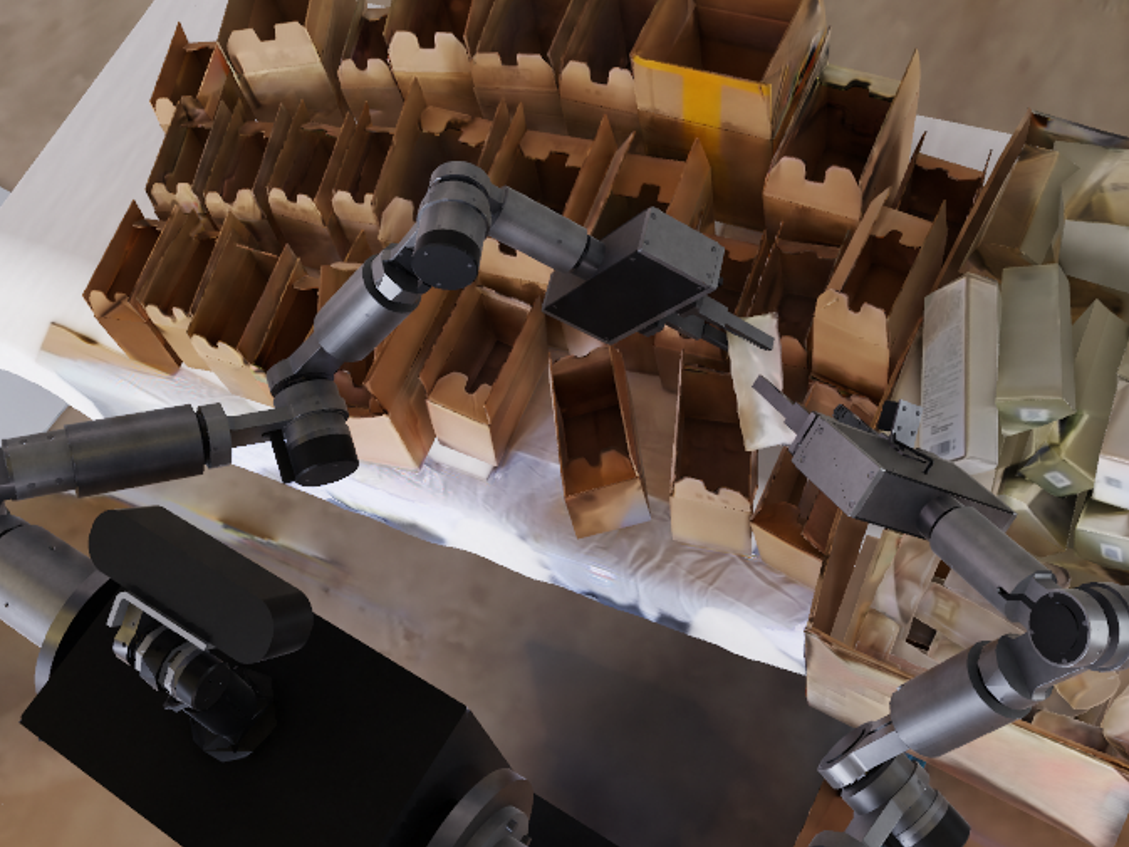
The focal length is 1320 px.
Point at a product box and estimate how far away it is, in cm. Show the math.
Pixel: (1025, 235)
Edge pixels: (993, 204), (1054, 234)
Size in pixels = √((1054 - 993)² + (234 - 204)²) = 68 px
Physical size ≈ 7.6 cm
Distance = focal length · physical size / size in pixels = 1320 · 7.6 / 68 = 147.5 cm
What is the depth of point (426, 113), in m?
1.82
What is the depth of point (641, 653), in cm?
219.1
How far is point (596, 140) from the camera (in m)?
1.67
